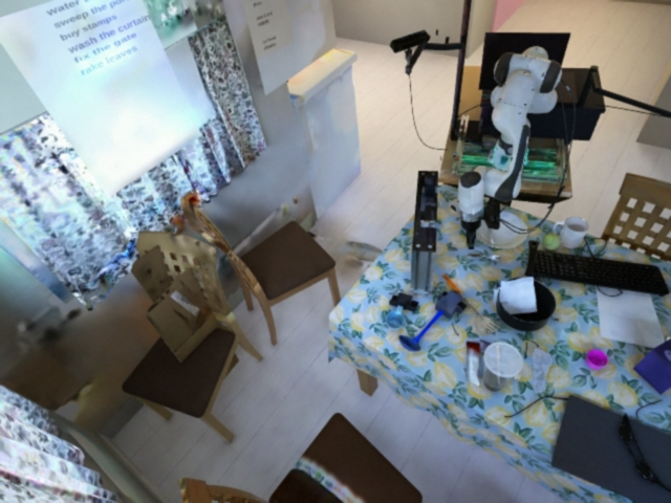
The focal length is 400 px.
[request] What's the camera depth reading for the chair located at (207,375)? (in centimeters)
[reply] 179 cm
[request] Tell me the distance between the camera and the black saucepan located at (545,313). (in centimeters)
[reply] 144 cm
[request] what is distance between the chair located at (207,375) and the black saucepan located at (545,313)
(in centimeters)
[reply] 140 cm
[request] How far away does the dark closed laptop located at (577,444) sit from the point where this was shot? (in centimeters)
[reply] 116 cm
